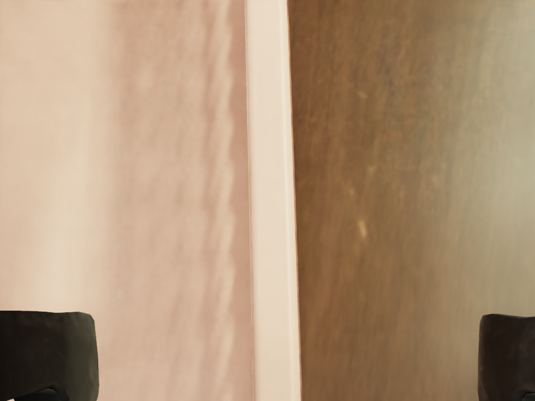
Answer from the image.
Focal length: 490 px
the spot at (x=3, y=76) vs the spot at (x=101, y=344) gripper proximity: The spot at (x=101, y=344).
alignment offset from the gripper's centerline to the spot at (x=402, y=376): 1.4 inches to the right / 1.3 inches down.
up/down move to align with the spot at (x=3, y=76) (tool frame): 2.3 inches up.
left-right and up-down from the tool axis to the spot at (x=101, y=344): 2.1 inches to the left / 0.9 inches down.
